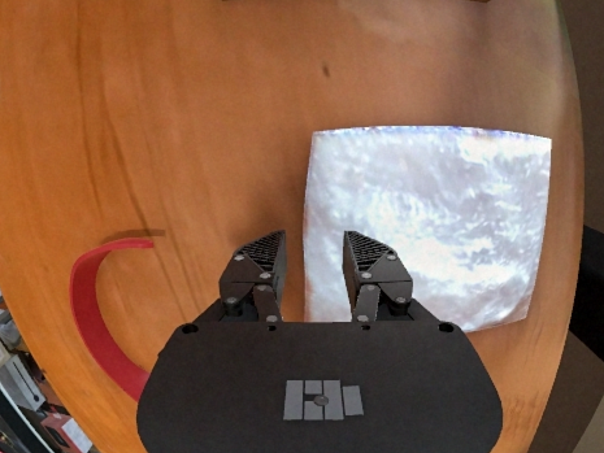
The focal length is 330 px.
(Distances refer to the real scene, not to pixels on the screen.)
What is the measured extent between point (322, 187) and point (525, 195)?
0.473 feet

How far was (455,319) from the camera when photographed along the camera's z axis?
0.221 metres

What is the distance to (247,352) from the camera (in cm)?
7.3

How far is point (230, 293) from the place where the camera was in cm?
12.7

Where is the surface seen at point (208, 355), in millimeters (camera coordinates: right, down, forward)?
(-22, 31, 71)

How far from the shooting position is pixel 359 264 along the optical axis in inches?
6.14

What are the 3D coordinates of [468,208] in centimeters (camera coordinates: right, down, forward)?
(10.6, -1.0, 19.1)

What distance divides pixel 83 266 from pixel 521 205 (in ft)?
1.044

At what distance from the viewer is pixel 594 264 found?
0.410m

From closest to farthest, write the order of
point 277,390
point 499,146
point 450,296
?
point 277,390
point 499,146
point 450,296

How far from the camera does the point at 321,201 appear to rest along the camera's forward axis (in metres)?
0.196

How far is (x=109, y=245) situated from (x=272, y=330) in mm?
156

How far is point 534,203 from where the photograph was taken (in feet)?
0.641

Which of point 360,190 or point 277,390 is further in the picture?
point 360,190

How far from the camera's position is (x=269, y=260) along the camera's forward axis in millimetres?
161

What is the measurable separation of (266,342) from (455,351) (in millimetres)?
46

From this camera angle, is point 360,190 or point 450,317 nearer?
point 360,190

